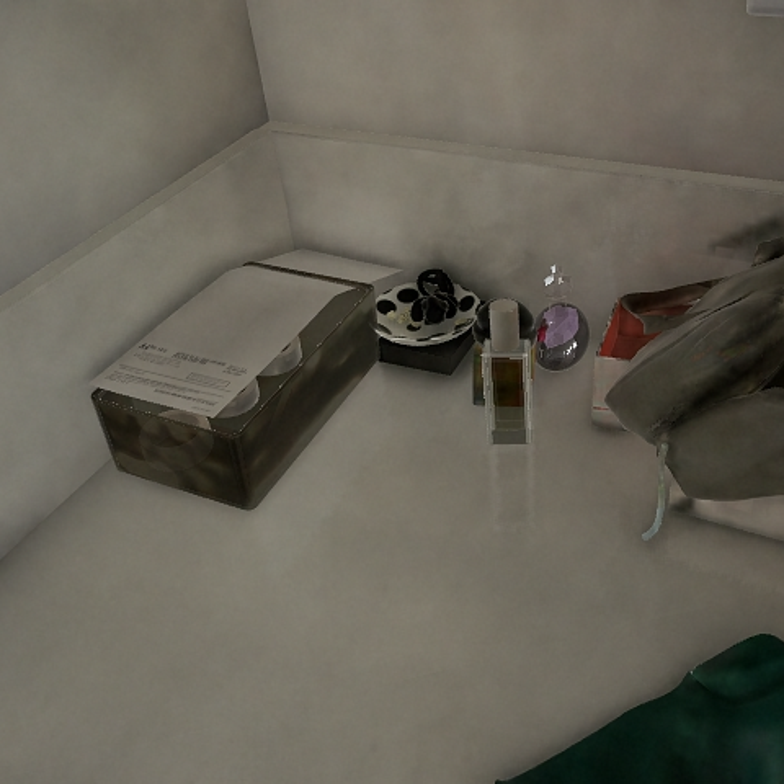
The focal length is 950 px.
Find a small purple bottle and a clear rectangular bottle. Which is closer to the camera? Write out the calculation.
Small purple bottle: at (552, 334), depth ≈ 75.8 cm
Clear rectangular bottle: at (505, 412), depth ≈ 68.5 cm
Depths: 68.5 < 75.8
Closer to the camera: clear rectangular bottle
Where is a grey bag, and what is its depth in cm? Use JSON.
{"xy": [755, 449], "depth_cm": 53.8}
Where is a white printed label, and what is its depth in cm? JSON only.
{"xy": [239, 343], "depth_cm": 69.9}
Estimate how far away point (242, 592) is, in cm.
60.5
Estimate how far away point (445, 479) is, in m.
0.680
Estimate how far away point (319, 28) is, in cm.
77.4
